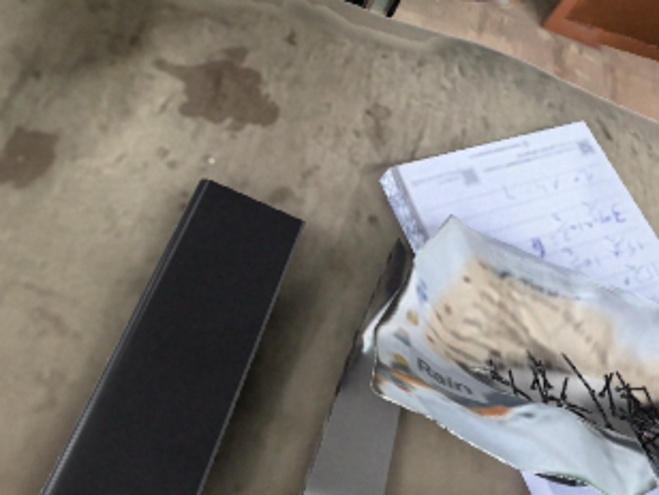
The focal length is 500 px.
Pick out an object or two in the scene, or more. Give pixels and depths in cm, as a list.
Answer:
- crumpled torn packet (458, 318): 17.9 cm

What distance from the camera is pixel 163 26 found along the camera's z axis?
218 mm

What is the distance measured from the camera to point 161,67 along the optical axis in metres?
0.21

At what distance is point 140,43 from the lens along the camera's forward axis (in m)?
0.21

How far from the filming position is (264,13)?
240mm

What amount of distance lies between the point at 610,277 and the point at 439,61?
126mm

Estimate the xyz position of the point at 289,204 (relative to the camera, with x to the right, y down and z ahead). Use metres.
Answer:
(-0.018, -0.017, 0.204)

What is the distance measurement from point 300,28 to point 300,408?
175mm

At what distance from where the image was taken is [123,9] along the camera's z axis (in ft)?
0.70

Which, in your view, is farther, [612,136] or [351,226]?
[612,136]

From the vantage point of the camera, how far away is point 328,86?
23.5cm

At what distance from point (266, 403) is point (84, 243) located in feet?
0.29

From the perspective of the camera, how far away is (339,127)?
228 millimetres

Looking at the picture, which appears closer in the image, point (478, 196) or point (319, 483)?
point (319, 483)

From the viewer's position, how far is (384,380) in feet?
0.39

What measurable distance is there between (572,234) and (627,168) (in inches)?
2.79

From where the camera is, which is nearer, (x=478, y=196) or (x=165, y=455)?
(x=165, y=455)

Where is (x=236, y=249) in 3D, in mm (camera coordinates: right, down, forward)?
(-34, 1, 170)
